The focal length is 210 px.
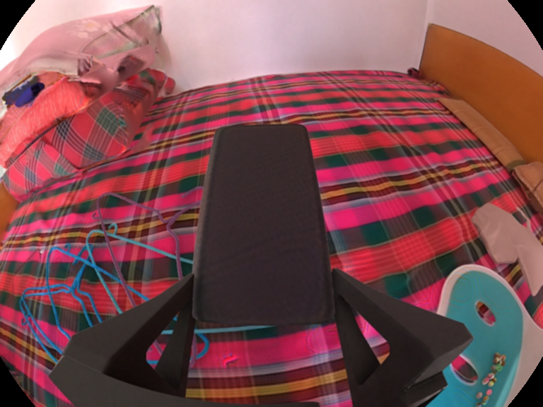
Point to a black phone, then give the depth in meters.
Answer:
[247,248], 0.114 meters

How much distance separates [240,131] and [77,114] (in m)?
0.586

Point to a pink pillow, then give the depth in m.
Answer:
[81,54], 0.291 m

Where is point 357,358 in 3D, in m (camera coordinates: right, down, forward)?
(0.039, 0.071, 0.075)

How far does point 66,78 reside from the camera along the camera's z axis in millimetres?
292

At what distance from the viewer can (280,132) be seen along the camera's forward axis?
0.159 meters

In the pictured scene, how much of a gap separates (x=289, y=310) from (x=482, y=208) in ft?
1.692

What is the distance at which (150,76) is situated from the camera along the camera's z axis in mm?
659

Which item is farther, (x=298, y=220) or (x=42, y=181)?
(x=42, y=181)

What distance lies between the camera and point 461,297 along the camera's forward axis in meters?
0.213

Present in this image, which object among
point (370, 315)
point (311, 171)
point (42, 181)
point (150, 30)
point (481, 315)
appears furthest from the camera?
point (150, 30)

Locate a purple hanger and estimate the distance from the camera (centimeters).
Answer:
(167, 227), 33.3 centimeters

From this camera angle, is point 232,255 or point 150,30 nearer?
point 232,255

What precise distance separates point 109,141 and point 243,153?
1.796 feet

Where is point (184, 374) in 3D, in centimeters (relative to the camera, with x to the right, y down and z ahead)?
(-4.1, 8.1, 7.3)

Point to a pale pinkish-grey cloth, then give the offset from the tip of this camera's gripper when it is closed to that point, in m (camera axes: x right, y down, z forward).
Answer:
[506,243], offset (0.467, 0.036, 0.122)

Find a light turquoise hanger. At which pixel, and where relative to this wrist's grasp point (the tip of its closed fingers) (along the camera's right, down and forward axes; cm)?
(224, 329), offset (-5.3, 11.2, 11.7)

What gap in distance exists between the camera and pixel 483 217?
0.961 feet

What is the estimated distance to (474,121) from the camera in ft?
1.643

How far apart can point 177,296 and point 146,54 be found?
0.903 m

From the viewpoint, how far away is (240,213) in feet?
0.407

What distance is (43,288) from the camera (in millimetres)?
245

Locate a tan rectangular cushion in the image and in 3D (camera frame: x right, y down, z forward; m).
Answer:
(501, 147), at (0.779, -0.190, 0.405)
